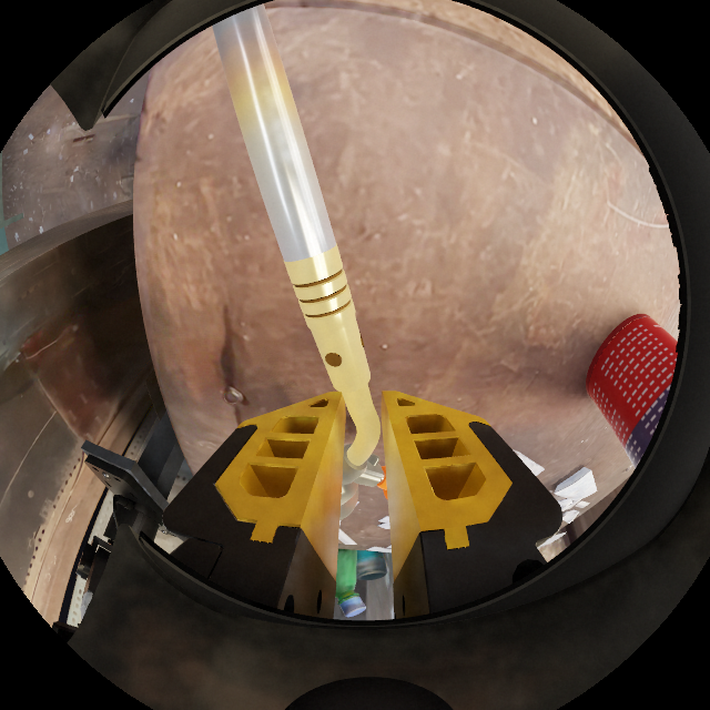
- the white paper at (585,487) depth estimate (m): 0.193
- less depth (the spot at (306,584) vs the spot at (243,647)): spot at (243,647)
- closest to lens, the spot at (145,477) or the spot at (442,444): spot at (442,444)
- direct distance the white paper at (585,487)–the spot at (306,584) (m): 0.302
